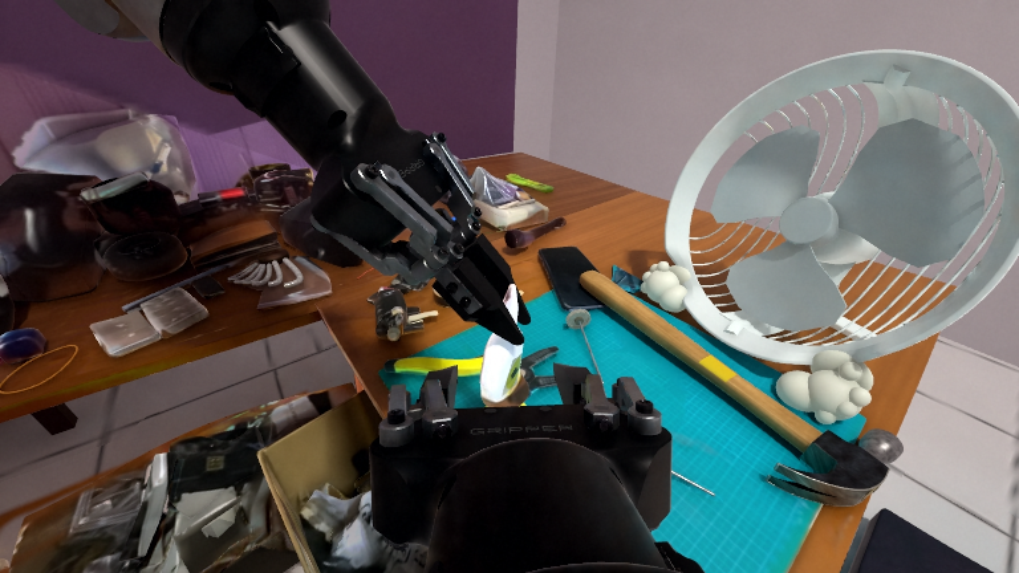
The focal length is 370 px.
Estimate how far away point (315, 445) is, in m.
0.446
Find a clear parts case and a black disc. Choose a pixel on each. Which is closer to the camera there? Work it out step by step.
Clear parts case: pixel (171, 313), depth ≈ 41.5 cm
Black disc: pixel (126, 254), depth ≈ 47.2 cm
Compare the depths: 41.5 < 47.2
Answer: clear parts case
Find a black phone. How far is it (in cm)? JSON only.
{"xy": [563, 279], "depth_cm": 48.1}
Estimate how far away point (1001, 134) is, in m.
0.238
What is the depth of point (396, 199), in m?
0.153
